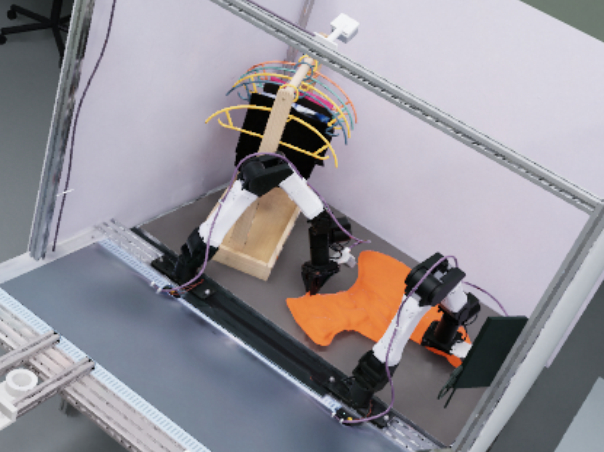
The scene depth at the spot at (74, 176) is 2.46 metres.
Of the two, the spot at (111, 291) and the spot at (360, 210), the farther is the spot at (360, 210).
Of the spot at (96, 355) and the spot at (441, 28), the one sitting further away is the spot at (441, 28).
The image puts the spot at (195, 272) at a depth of 2.55 metres.
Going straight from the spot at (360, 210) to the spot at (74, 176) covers 1.06 metres.
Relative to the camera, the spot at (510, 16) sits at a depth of 2.63 metres.
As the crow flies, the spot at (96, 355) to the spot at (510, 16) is 1.50 metres.
